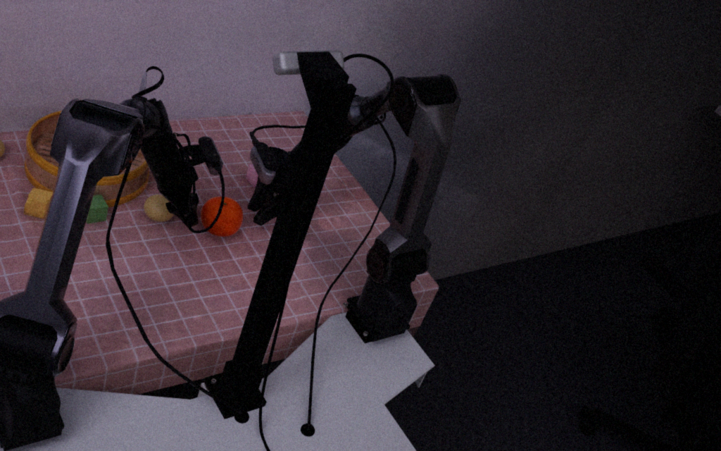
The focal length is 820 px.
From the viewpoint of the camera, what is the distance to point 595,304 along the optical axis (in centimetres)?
299.1

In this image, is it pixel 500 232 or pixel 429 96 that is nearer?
pixel 429 96

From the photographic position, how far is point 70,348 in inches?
41.16

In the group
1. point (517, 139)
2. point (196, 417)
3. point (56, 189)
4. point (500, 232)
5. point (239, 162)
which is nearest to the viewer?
point (56, 189)

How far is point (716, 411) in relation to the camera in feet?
6.402

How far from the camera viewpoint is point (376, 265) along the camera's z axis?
1353 millimetres

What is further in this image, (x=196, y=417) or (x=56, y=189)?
(x=196, y=417)

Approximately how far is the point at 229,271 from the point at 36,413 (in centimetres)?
47.6

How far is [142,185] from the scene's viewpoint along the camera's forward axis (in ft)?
5.034

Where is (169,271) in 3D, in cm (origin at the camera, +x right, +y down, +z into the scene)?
(-32.7, 7.9, 139.9)

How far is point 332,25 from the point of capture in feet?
5.978

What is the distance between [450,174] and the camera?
245.5 cm

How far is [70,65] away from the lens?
5.058 feet

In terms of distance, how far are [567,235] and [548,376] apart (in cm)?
72.0

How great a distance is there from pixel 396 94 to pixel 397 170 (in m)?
1.065

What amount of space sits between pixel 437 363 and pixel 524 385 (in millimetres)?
288

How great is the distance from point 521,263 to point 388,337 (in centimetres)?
170.5

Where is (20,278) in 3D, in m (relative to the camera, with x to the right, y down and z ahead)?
(-0.537, 0.084, 1.289)

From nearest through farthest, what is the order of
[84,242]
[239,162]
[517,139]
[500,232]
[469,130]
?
1. [84,242]
2. [239,162]
3. [469,130]
4. [517,139]
5. [500,232]

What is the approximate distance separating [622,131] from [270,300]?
2074 millimetres

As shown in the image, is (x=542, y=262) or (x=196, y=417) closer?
(x=196, y=417)

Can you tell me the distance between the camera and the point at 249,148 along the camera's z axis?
1.759m

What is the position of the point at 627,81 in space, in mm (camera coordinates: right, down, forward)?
(864, -466, 2644)
